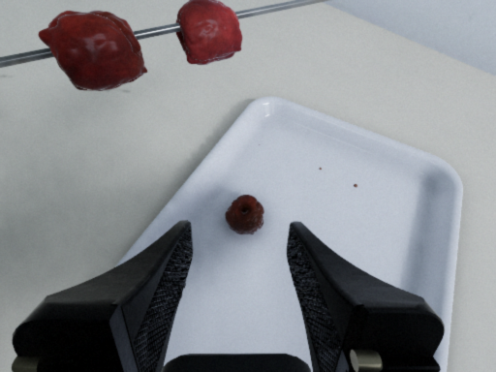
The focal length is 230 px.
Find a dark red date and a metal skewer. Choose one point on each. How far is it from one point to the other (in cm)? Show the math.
Dark red date: pixel (242, 216), depth ~ 15.8 cm
Metal skewer: pixel (281, 6), depth ~ 9.6 cm
Difference in the image plane ~ 9.6 cm
Depth difference = 15.8 - 9.6 = 6.2 cm
Distance = sqrt(difference in the image plane**2 + depth difference**2) = sqrt(9.6**2 + 6.2**2) = 11.4 cm
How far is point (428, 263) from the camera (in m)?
0.16
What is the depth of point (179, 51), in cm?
29.9
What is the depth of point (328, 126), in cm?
21.9
